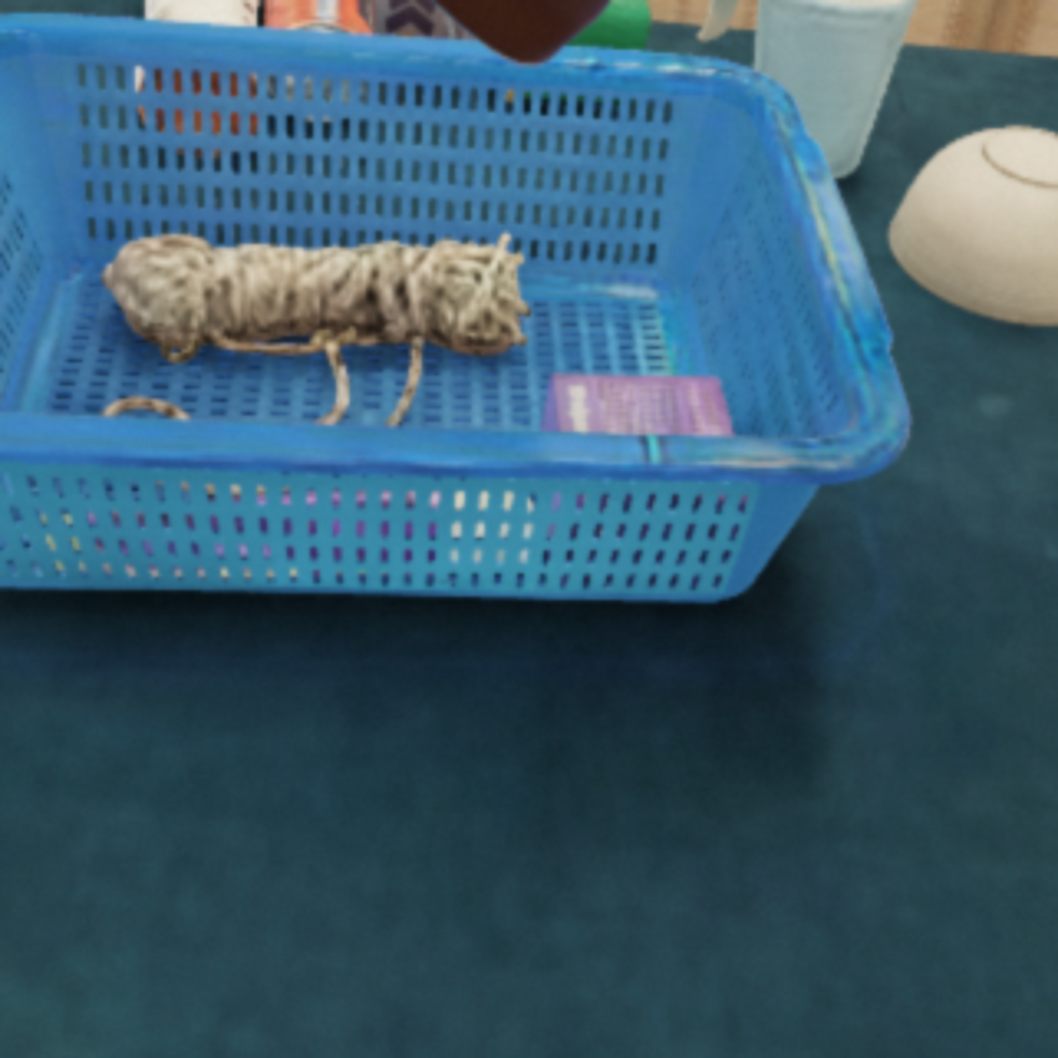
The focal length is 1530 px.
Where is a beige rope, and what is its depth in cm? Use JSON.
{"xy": [443, 298], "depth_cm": 62.3}
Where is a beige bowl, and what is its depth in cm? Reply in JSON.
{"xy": [1043, 196], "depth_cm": 70.5}
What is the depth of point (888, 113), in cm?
86.8
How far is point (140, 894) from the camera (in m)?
0.442
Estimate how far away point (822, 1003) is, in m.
0.440
